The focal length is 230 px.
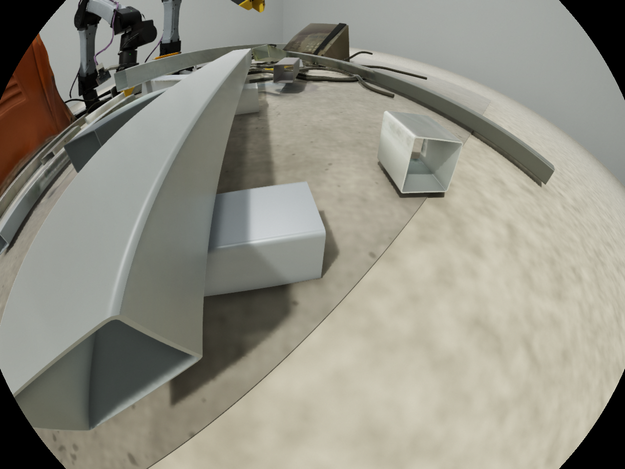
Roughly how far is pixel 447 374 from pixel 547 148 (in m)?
0.75

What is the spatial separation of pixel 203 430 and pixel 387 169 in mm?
206

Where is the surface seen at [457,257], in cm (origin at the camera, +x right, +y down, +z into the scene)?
(9.7, 1.6, 13.7)

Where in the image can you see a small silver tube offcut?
[394,138]

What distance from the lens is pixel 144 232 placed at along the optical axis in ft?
0.12

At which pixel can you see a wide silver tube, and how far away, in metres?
[92, 283], 0.027 metres

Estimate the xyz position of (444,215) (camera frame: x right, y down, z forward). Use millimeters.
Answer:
(104, -15, 164)

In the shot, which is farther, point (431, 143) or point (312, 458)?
point (431, 143)

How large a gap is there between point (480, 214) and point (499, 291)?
0.08 m

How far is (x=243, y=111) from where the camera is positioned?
28.6cm

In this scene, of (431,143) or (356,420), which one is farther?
(431,143)

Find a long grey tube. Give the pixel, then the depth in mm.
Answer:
(472, 120), 290 mm

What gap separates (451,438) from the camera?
0.213 feet

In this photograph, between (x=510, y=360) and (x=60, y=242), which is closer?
(x=60, y=242)

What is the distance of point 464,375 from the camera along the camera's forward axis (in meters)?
0.09

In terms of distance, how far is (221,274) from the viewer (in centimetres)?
10.0

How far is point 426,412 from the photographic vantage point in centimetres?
7.6

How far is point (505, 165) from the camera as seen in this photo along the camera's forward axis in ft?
0.81

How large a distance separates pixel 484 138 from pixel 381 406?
16.77 inches

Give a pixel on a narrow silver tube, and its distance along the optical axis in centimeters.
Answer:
[57,164], 20.3 centimeters

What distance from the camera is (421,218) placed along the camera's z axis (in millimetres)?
160
